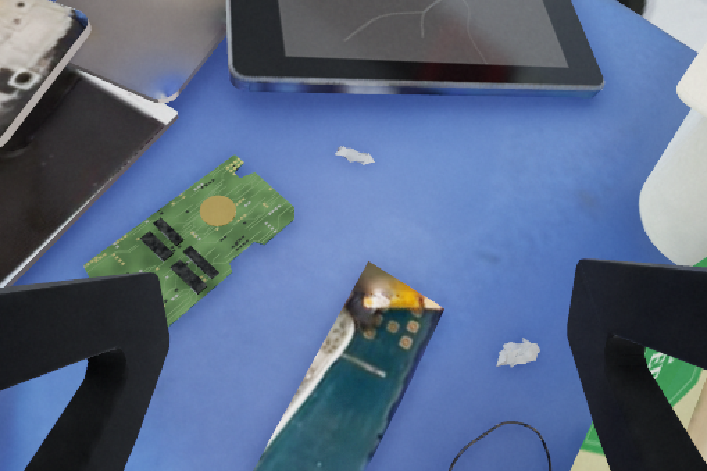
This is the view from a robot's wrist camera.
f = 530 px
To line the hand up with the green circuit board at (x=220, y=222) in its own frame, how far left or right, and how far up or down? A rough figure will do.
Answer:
left by 0.07 m, then down by 0.03 m
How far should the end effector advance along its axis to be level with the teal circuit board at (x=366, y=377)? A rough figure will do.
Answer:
0.09 m
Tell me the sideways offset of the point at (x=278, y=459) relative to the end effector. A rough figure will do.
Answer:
left by 0.04 m
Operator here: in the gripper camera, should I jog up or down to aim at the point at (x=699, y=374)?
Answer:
down
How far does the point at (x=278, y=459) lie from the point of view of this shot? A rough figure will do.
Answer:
0.19 m
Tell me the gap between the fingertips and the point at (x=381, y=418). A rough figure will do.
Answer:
0.13 m
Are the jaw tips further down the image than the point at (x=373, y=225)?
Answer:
yes
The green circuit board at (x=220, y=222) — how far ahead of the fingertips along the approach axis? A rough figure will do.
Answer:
0.13 m
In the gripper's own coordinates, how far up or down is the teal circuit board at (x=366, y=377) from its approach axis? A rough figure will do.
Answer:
down by 0.08 m
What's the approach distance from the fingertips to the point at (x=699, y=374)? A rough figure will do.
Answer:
0.06 m
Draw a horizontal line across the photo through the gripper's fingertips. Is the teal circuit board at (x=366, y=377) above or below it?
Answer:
below
